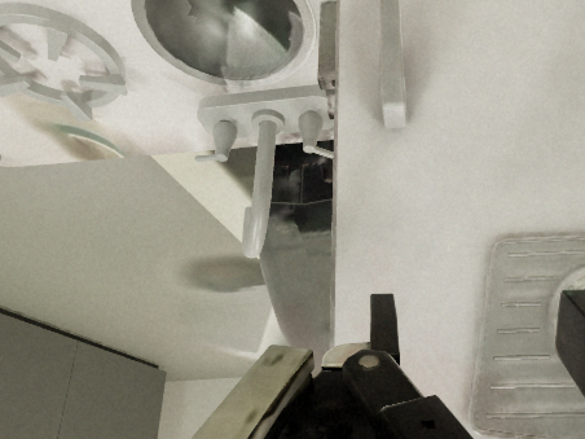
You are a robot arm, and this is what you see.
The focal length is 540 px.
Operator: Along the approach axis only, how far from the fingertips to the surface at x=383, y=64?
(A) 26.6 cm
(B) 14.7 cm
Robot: (B)
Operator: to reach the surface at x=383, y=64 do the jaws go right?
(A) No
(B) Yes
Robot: (A)
